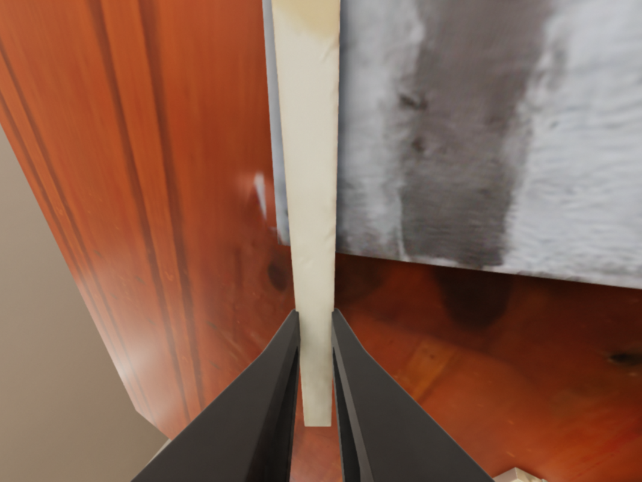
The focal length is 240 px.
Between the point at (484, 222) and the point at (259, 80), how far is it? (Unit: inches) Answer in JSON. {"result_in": 4.5}
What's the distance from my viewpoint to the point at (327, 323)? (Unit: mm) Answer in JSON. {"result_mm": 102}
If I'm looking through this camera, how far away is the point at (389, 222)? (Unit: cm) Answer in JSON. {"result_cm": 8.3}
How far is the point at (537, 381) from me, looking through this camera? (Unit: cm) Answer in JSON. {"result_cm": 11.8}
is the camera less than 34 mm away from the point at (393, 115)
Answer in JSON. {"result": false}
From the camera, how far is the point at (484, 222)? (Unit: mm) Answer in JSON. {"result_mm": 71}
